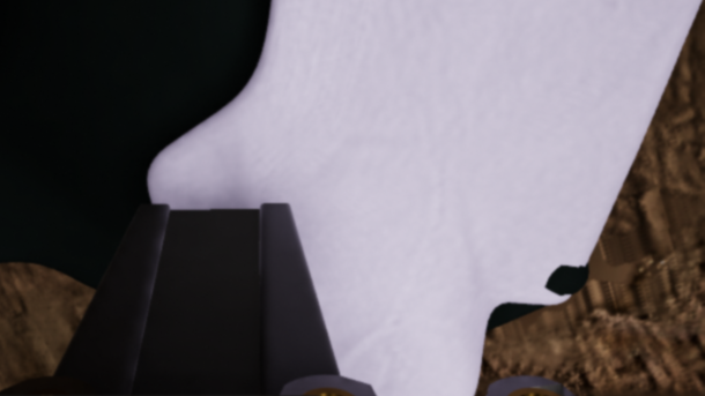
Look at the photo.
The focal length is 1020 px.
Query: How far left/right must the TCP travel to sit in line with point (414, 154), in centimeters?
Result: Right by 3.2 cm.
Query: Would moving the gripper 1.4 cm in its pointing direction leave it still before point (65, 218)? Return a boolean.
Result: True
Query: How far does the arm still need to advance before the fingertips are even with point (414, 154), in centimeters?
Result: 1.5 cm.
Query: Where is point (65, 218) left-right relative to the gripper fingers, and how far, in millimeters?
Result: Left by 28 mm.
